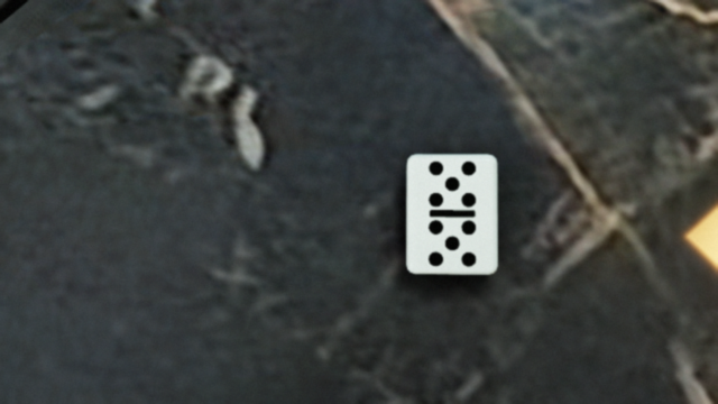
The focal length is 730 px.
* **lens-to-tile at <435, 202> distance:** 6.9 inches
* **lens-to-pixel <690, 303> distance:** 7.2 inches
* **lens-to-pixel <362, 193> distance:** 7.5 inches
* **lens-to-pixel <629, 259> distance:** 7.3 inches
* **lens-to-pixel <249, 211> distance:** 7.6 inches
